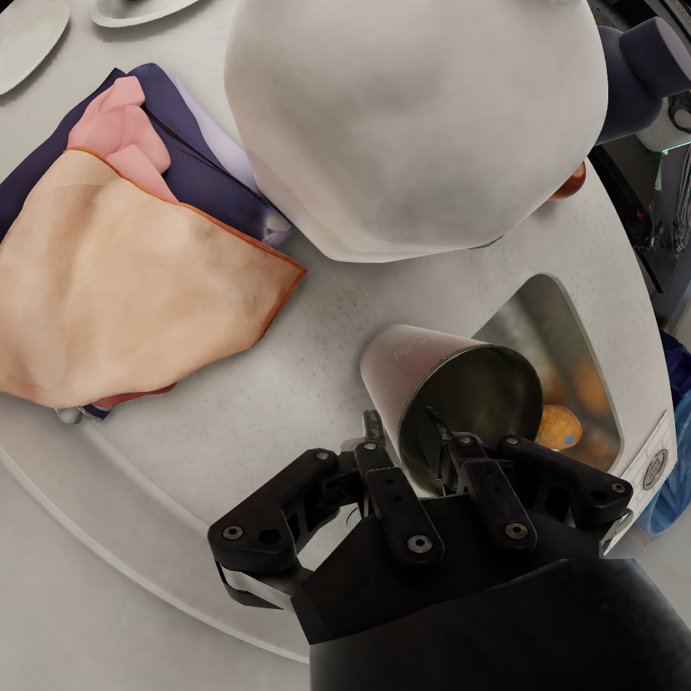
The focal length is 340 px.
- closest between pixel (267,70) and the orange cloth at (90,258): Pixel (267,70)
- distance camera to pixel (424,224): 102 mm
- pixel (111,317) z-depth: 177 mm
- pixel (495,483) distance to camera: 86 mm
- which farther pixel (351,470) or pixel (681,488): Pixel (681,488)
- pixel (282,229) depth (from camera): 245 mm
